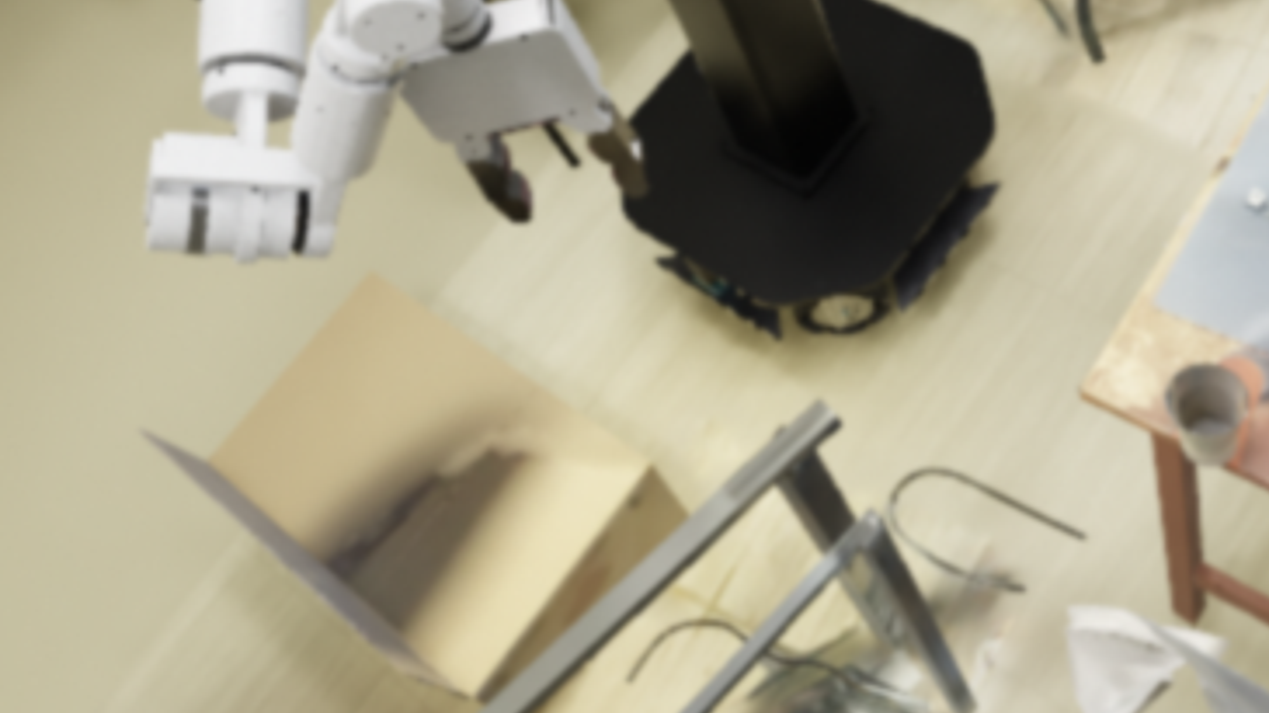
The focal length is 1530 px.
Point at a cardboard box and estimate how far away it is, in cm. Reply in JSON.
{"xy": [443, 568], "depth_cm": 212.1}
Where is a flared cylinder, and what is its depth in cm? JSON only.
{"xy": [1215, 412], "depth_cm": 138.3}
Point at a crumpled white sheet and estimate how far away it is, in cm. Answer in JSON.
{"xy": [1135, 679], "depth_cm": 129.2}
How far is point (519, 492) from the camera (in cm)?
215.0
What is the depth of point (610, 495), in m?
2.103
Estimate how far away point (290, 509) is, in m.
2.253
